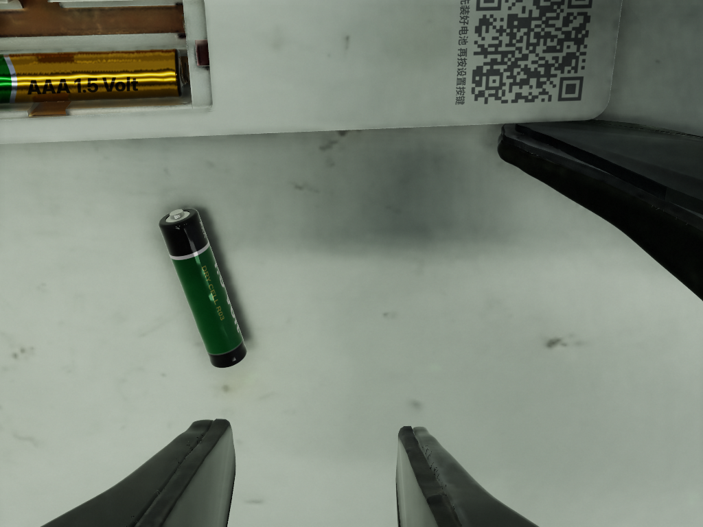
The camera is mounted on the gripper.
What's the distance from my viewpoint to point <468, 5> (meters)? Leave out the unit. 0.168
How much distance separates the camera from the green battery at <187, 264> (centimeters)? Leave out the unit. 19.8
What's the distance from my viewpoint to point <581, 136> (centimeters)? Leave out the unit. 17.7
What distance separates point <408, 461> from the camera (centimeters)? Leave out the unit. 12.6
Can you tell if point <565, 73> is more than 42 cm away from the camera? No
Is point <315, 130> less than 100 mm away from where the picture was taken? No
